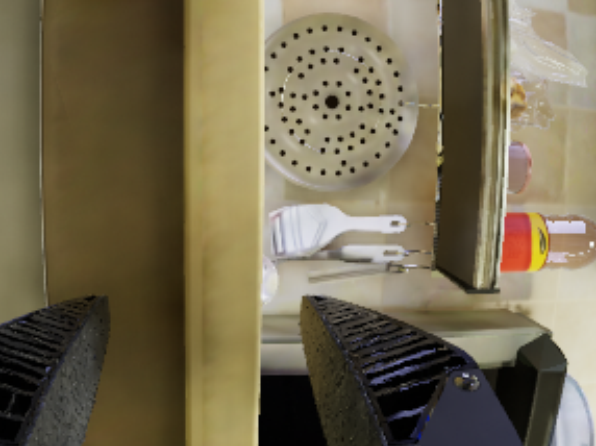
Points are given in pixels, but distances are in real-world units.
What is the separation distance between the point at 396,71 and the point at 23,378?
728 millimetres

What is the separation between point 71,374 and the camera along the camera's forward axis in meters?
0.110

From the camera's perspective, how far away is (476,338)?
0.739 metres

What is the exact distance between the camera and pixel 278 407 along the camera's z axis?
0.711 meters

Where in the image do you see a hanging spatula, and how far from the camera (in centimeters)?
(294, 226), 77.2 centimeters

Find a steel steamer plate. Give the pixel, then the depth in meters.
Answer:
(349,130), 0.770 meters

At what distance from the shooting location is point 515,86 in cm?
70.0

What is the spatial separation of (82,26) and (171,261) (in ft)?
0.266

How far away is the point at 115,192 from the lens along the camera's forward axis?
17.9 centimetres

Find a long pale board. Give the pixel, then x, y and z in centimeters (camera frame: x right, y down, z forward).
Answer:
(228,84), at (-1.4, -2.8, 11.7)

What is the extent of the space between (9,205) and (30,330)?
10.3 cm

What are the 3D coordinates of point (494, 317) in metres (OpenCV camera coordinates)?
(0.289, 0.134, 0.824)

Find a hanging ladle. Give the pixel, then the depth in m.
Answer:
(365, 257), 0.801 m

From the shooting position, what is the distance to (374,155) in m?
0.780

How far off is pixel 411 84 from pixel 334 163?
14.9 cm

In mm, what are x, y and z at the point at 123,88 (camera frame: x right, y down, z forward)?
(-53, -42, 175)

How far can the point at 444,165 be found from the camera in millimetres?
805

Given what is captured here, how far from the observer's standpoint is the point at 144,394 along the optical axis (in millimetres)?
189
